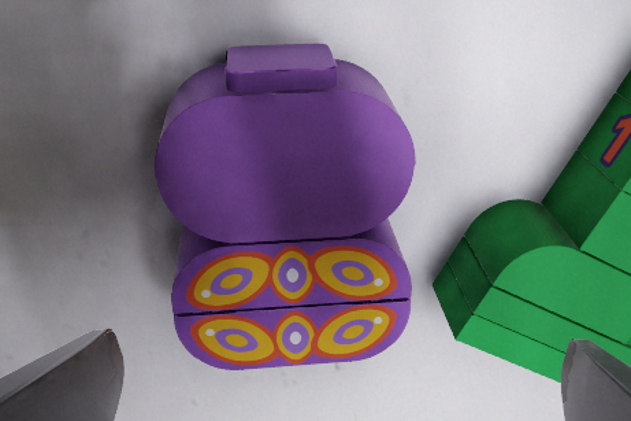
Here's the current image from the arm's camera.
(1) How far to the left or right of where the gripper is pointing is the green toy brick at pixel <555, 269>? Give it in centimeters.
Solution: 5.7 centimeters right to line up with the green toy brick at pixel <555, 269>.
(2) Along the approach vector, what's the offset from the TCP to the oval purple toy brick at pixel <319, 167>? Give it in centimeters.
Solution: Roughly 6.0 centimeters ahead of the tips.
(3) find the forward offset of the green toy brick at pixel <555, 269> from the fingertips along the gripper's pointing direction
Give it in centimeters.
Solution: I'd say 5.5 centimeters.
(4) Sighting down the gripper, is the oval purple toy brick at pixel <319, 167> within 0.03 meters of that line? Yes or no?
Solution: Yes
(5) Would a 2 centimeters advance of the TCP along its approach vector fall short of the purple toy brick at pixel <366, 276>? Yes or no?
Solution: Yes
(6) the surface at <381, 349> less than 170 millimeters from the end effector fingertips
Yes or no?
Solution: Yes
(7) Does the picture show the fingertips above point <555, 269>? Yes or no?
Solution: No.
